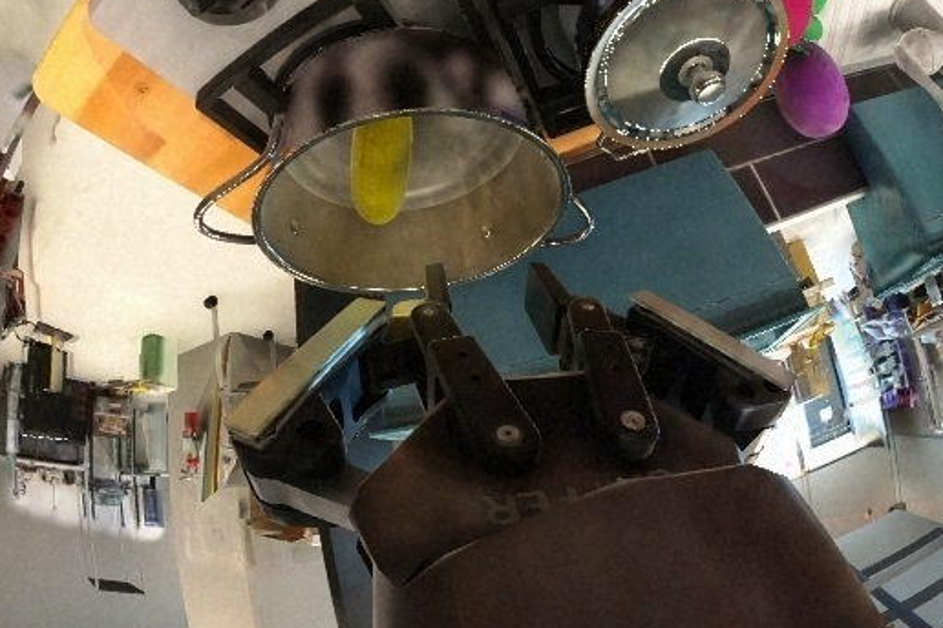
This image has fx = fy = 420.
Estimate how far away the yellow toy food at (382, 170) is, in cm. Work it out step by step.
True span ≈ 2.7 cm
Edges: (351, 170), (409, 170)
Apparent span = 409 - 351 = 58 px
Depth = focal length · true span / apparent span = 420 · 2.7 / 58 = 19.6 cm
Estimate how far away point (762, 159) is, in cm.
22.4
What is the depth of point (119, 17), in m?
0.122
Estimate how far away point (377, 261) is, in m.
0.228
